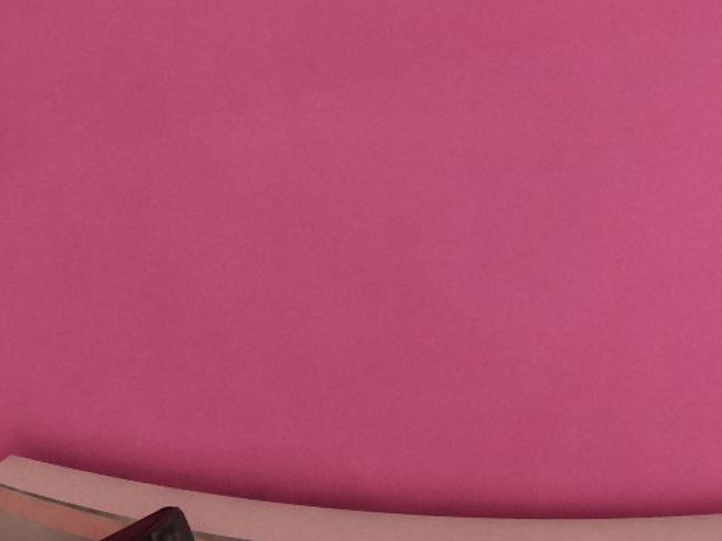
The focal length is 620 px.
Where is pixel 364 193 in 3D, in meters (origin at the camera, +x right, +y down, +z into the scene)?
(0.001, -0.016, 0.127)

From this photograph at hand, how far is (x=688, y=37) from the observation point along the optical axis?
0.361 ft

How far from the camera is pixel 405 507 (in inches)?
5.41

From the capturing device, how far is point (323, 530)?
12.6cm

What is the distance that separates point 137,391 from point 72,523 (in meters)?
0.037

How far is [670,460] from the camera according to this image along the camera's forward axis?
125mm

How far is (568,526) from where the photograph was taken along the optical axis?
0.124 m

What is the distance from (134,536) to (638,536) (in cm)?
10.2

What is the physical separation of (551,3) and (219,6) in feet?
0.235

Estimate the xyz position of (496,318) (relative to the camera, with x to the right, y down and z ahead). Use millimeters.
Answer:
(28, 10, 127)

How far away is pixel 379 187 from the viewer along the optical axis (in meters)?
0.127

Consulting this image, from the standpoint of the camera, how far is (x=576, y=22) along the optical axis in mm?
114

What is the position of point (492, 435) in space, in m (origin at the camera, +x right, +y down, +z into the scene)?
(0.028, 0.037, 0.131)

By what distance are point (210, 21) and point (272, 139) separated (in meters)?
0.031

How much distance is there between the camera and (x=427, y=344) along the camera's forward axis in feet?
0.427

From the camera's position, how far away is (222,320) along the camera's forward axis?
5.41 inches

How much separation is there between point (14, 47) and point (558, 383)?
15.7cm

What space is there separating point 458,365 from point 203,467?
0.068 m
